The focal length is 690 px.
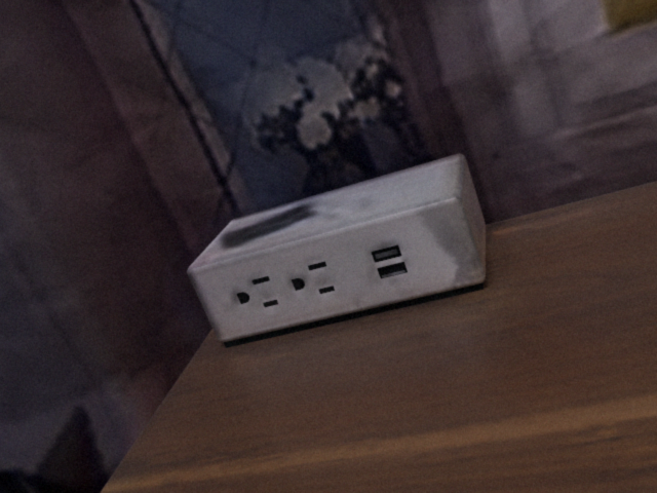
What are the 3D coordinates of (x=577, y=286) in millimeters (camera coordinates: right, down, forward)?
(104, 16, 286)

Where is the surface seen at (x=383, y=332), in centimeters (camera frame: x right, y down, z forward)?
(2.5, 3.9, 31.0)

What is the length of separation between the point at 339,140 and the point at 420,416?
193 mm

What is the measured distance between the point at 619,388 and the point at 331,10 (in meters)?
0.232

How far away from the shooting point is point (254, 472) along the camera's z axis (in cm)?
25.0

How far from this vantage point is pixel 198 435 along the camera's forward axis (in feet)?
0.941

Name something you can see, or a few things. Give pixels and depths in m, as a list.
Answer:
- white power socket box (392, 240): 0.310 m

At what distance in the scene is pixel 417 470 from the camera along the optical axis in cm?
22.0

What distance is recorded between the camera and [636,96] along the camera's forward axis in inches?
13.33

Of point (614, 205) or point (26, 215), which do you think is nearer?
point (614, 205)

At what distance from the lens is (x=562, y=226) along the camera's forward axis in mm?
343

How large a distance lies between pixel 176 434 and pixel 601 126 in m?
0.255

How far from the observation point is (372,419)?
25.3 cm

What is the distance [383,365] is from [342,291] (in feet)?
0.171

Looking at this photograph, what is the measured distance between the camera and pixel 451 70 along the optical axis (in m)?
0.356

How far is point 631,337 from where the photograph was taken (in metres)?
0.242

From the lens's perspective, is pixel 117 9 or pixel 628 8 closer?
pixel 628 8

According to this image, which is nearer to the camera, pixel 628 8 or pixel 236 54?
pixel 628 8
